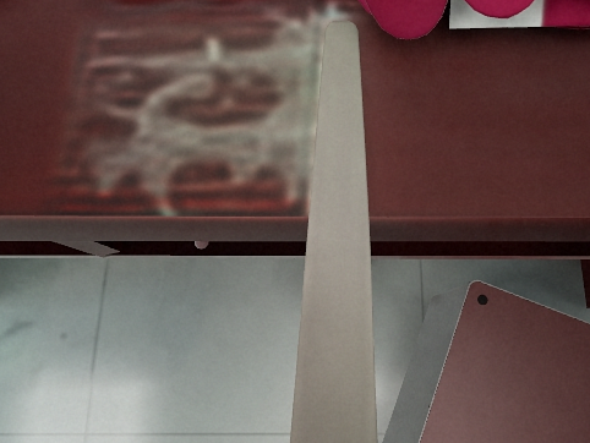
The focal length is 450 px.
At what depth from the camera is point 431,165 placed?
11.9cm

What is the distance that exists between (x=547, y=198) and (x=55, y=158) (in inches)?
5.25

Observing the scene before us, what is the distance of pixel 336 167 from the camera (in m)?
0.120

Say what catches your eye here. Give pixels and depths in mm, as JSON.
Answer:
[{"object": "long thin strip", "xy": [349, 383], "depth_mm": 107}]

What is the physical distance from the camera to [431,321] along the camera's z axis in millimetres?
686

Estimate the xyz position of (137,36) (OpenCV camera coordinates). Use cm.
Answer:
(-4.4, -5.5, 13.9)

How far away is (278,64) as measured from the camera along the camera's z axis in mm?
131

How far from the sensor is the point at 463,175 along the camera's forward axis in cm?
11.7

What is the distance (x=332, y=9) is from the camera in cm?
13.4

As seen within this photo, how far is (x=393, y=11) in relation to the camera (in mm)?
116

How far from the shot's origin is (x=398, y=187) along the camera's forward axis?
0.119 meters

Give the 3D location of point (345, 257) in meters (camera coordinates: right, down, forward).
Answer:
(0.015, 0.009, 0.114)
